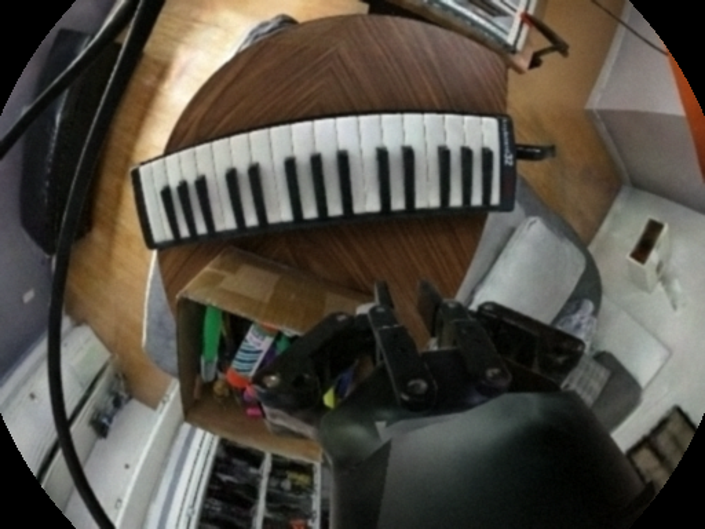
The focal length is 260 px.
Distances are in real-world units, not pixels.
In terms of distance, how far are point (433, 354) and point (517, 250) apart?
23.29 inches

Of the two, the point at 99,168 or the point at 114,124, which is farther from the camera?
the point at 99,168

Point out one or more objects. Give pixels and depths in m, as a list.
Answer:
- green highlighter (207, 361): 0.242 m
- curved black attachment (528, 154): 0.213 m
- glue stick (240, 368): 0.239 m

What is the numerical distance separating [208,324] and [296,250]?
12.3 cm

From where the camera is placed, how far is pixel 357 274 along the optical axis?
298mm

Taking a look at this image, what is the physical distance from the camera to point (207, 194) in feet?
0.70

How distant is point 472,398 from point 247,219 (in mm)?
222

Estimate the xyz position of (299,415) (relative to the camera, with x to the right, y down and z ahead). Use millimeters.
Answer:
(-17, 48, 74)

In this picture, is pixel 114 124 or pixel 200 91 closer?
pixel 200 91

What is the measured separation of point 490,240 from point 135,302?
206.2cm

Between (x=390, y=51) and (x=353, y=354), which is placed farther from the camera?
(x=390, y=51)

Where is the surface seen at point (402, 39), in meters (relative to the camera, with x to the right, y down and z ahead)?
(0.051, -0.228, 0.195)

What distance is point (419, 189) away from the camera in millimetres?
220

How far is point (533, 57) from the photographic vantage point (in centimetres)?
36.3

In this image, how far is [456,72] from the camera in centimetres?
20.9

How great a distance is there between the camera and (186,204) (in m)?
0.21

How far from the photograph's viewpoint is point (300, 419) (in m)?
0.07

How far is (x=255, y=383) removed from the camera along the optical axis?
0.08 m
